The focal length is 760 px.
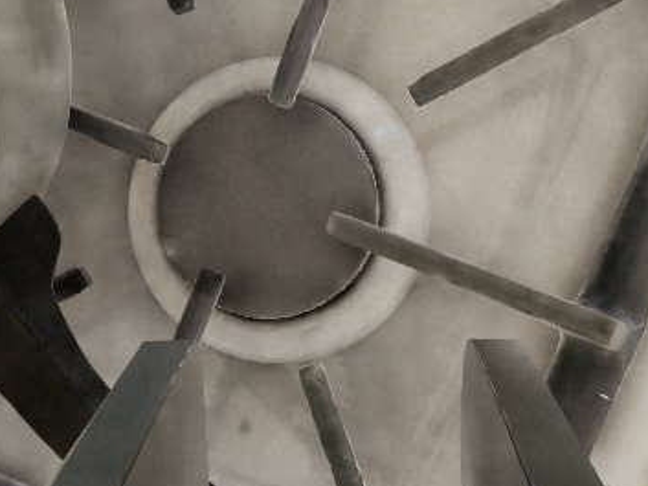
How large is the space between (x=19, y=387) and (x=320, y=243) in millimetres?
93

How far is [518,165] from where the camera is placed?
0.256 m

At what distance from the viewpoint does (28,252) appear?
0.607ft

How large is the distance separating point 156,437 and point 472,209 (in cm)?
20.5

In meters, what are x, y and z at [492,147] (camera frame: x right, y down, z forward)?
(0.057, -0.032, 0.257)

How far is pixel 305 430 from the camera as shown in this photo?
26.0cm

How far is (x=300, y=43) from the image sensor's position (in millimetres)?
205

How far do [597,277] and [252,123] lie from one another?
11.2 cm

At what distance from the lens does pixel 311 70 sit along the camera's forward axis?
0.854 ft

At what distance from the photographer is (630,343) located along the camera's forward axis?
211 mm

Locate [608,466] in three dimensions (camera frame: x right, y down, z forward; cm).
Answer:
(8.5, 6.7, 22.3)

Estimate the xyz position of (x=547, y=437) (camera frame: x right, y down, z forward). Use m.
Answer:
(0.018, 0.016, 0.060)

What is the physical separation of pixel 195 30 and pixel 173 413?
217mm

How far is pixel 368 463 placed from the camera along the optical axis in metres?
0.258

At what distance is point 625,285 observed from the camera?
213 millimetres

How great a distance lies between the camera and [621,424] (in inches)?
8.77

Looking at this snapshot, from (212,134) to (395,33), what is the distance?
0.243 ft
